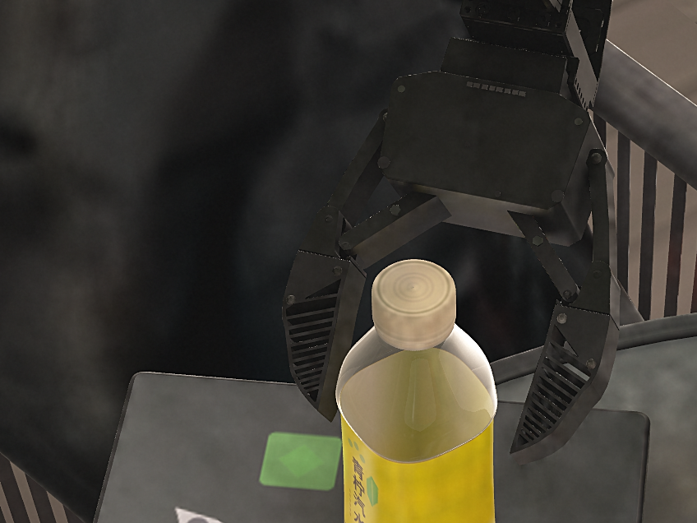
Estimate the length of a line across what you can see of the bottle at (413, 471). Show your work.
Actual size ≈ 5.9 cm
Edge pixels: (343, 474), (492, 469)
Size in the image = √((492 - 343)² + (474 - 469)²) = 149 px
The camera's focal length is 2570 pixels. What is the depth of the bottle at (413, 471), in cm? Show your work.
Distance from the camera = focal length × actual size / size in the image = 2570 × 5.9 / 149 = 101.8 cm
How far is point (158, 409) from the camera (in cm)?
113.4
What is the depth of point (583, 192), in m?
1.016
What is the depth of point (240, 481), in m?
1.107
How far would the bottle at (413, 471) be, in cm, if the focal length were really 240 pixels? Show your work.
Distance from the camera = focal length × actual size / size in the image = 240 × 5.9 / 149 = 9.5 cm
